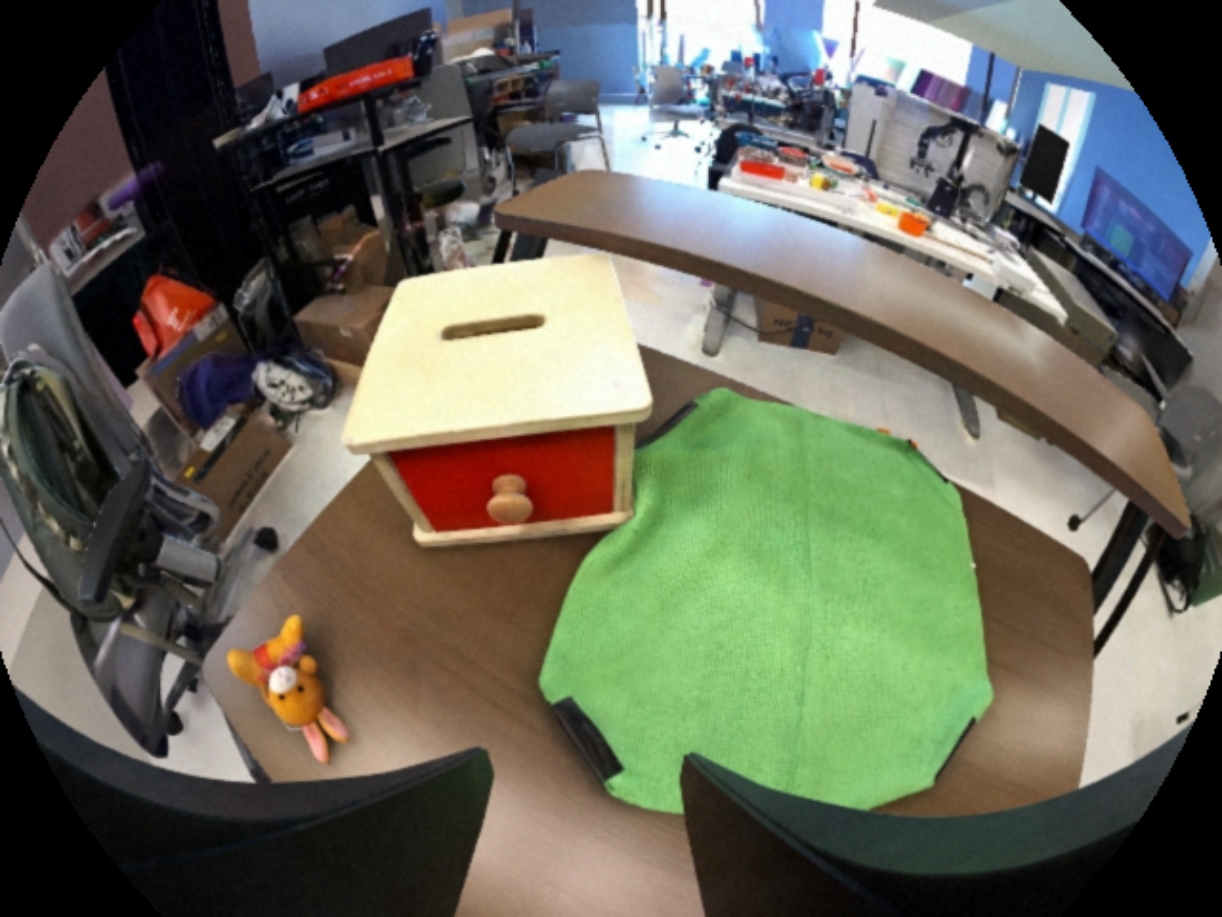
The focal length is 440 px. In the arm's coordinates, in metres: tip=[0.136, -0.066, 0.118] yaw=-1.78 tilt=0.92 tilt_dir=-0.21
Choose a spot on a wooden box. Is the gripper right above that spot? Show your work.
Wooden box: pixel (510, 394)
Going straight down, the gripper lands at: (598, 756)
Error right in the image ≈ -0.040 m
Error up in the image ≈ 0.148 m
Image right, in the arm's axes = (cos(yaw), sin(yaw)) = (cos(-1.78), sin(-1.78)) = (-0.208, -0.978)
Image up, in the arm's axes = (-sin(yaw), cos(yaw)) = (0.978, -0.208)
Move = error right × image right + error up × image up = -0.040 × (-0.208, -0.978) + 0.148 × (0.978, -0.208) = (0.153, 0.008) m
New position = tip + move = (0.136, -0.066) + (0.153, 0.008) = (0.289, -0.058) m
Distance to move = √(0.153² + 0.008²) = 0.153 m
Lined up (within 0.02 m)? 0.153 ≥ 0.02, so no
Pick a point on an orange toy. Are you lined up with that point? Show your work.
Orange toy: pixel (281, 684)
Going straight down, the gripper lands at: (598, 756)
Error right in the image ≈ -0.176 m
Error up in the image ≈ 0.011 m
Image right, in the arm's axes = (cos(yaw), sin(yaw)) = (cos(-1.78), sin(-1.78)) = (-0.208, -0.978)
Image up, in the arm's axes = (-sin(yaw), cos(yaw)) = (0.978, -0.208)
Move = error right × image right + error up × image up = -0.176 × (-0.208, -0.978) + 0.011 × (0.978, -0.208) = (0.047, 0.170) m
New position = tip + move = (0.136, -0.066) + (0.047, 0.170) = (0.183, 0.104) m
Distance to move = √(0.047² + 0.170²) = 0.176 m
Lined up (within 0.02 m)? 0.176 ≥ 0.02, so no
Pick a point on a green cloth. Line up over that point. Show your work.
Green cloth: pixel (737, 627)
Going straight down, the gripper lands at: (598, 756)
Error right in the image ≈ 0.079 m
Error up in the image ≈ 0.070 m
Image right, in the arm's axes = (cos(yaw), sin(yaw)) = (cos(-1.78), sin(-1.78)) = (-0.208, -0.978)
Image up, in the arm's axes = (-sin(yaw), cos(yaw)) = (0.978, -0.208)
Move = error right × image right + error up × image up = 0.079 × (-0.208, -0.978) + 0.070 × (0.978, -0.208) = (0.052, -0.092) m
New position = tip + move = (0.136, -0.066) + (0.052, -0.092) = (0.188, -0.158) m
Distance to move = √(0.052² + (-0.092)²) = 0.106 m
Lined up to begin with (within 0.02 m)? 0.106 ≥ 0.02, so no
